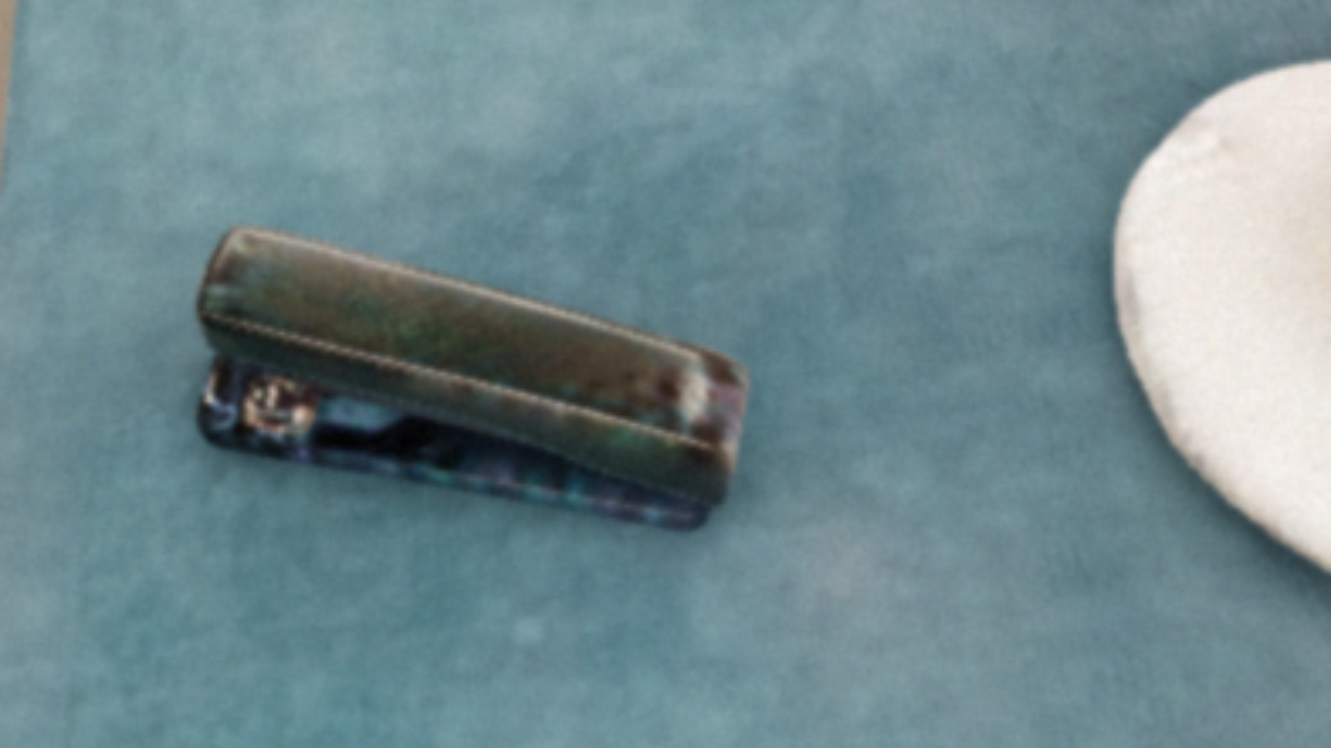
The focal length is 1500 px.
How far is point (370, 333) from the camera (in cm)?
30.9
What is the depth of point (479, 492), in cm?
34.2
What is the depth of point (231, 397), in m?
0.350
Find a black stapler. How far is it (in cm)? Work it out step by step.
Location: (658, 458)
Edges: (200, 330), (741, 428)
Apparent size = √((741 − 200)² + (428 − 330)²) = 550 px
Actual size ≈ 11.4 cm
Distance = focal length × actual size ÷ apparent size = 1500 × 11.4 ÷ 550 = 31.1 cm
